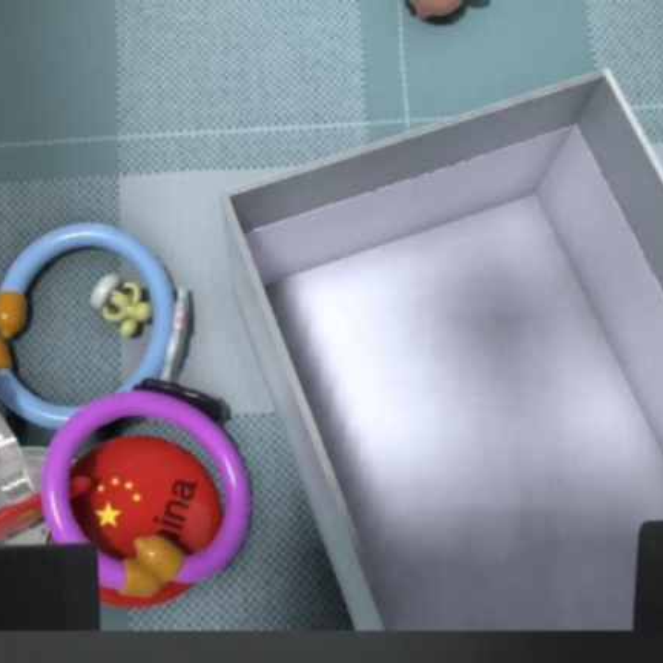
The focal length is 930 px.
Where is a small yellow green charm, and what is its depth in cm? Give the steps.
Location: (109, 287)
Edge pixels: (99, 282), (141, 320)
Span in pixels = √((141 - 99)² + (320 - 282)²) = 57 px
Real span ≈ 1.6 cm
Distance from the camera = focal length × real span / span in pixels = 930 × 1.6 / 57 = 26.1 cm
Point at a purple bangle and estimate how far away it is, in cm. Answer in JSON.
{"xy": [161, 401], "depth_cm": 24.5}
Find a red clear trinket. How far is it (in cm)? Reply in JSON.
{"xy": [16, 508], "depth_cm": 22.8}
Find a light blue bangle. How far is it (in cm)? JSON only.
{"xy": [6, 313], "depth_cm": 26.0}
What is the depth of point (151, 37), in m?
0.300
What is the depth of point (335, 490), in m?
0.190
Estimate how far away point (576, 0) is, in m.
0.306
